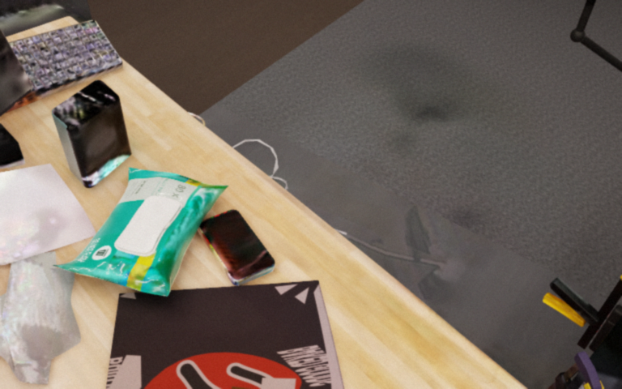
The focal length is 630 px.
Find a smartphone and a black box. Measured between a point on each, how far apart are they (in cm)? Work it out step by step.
Smartphone: pixel (232, 258), depth ≈ 95.6 cm
Black box: pixel (106, 138), depth ≈ 105.3 cm
Gap across the image ≈ 29.4 cm
Depth gap = 105.3 - 95.6 = 9.7 cm
Straight-line distance = √(gap across the image² + depth gap²) = √(29.4² + 9.7²) = 31.0 cm
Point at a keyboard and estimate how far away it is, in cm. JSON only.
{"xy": [92, 55], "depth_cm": 132.2}
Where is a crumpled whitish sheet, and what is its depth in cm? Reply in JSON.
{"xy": [34, 281], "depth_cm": 92.0}
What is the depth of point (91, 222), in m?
1.013
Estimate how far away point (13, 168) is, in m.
1.092
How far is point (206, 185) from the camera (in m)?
1.033
